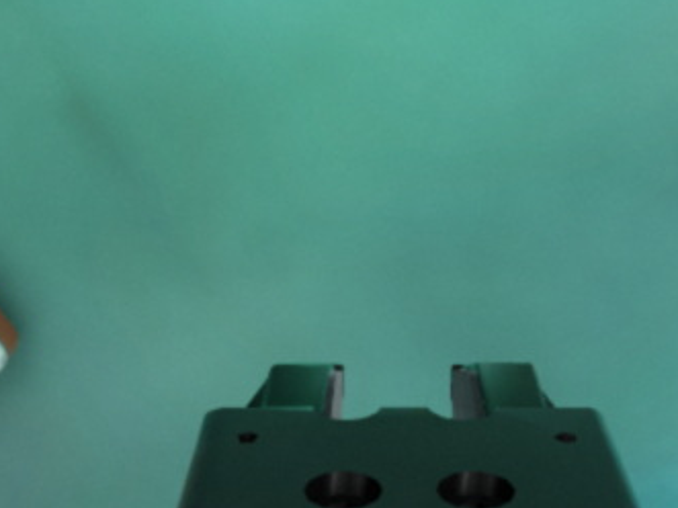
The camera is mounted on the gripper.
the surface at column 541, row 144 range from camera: 0.209 meters
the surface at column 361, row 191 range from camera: 0.213 meters
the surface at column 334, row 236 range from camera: 0.216 meters
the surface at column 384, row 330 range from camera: 0.223 meters
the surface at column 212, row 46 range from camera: 0.203 meters
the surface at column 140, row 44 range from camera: 0.203 meters
